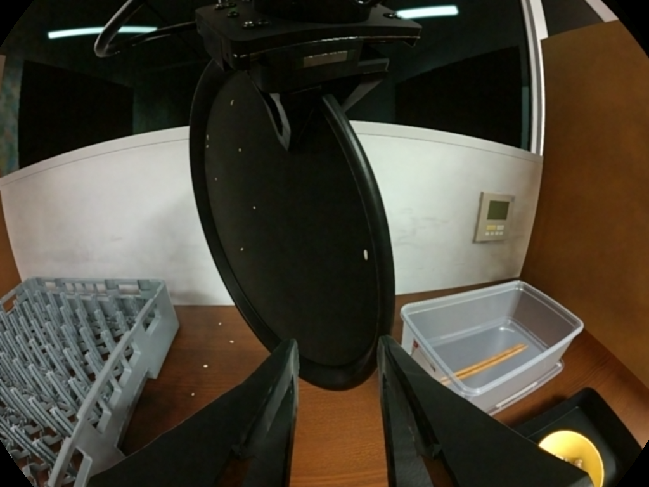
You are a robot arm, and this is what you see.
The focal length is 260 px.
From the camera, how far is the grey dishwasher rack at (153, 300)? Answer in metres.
Close to 0.368m.
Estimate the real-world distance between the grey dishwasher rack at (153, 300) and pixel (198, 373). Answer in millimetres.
approx 143mm
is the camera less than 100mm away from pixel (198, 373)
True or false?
false
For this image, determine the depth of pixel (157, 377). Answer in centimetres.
I'd estimate 32.8cm.
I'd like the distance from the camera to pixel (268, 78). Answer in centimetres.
About 8.6cm.
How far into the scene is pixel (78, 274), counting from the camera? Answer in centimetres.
About 46.1cm from the camera.
